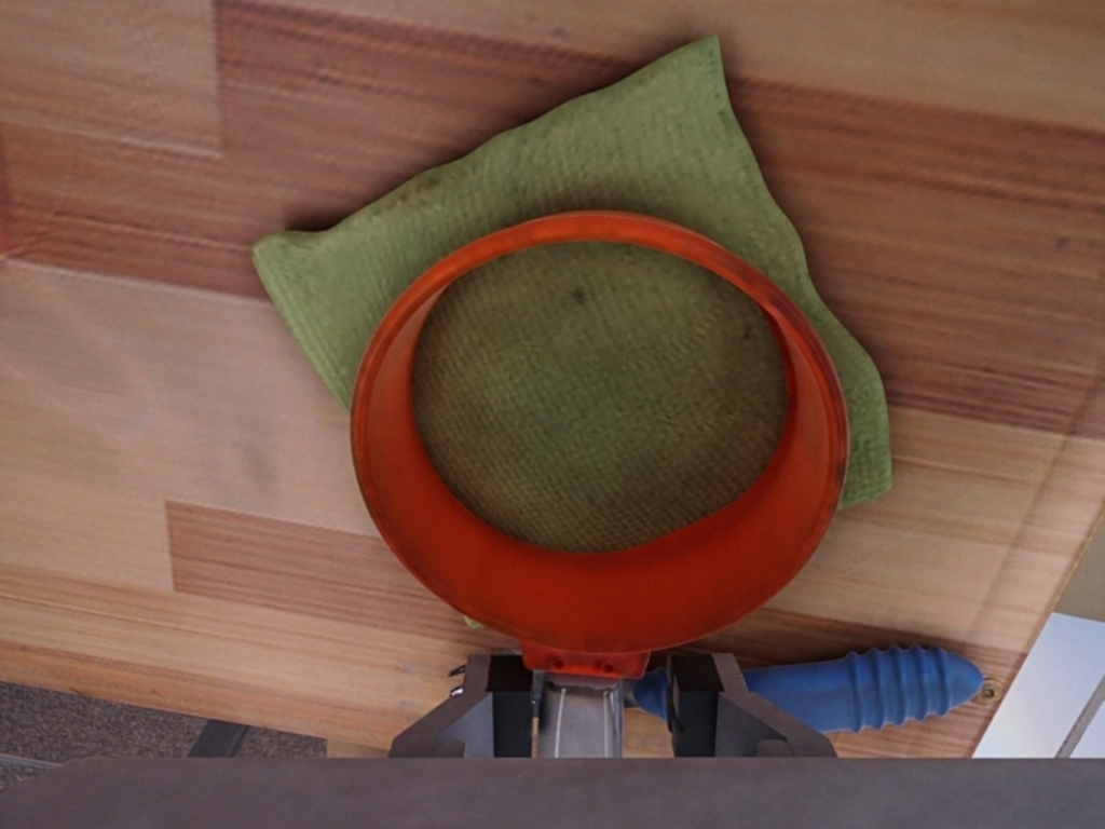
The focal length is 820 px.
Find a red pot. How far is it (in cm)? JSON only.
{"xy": [709, 584], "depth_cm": 17.1}
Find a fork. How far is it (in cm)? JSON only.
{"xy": [819, 704], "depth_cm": 19.5}
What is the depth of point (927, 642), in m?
0.20
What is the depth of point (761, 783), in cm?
12.9
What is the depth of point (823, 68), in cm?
14.8
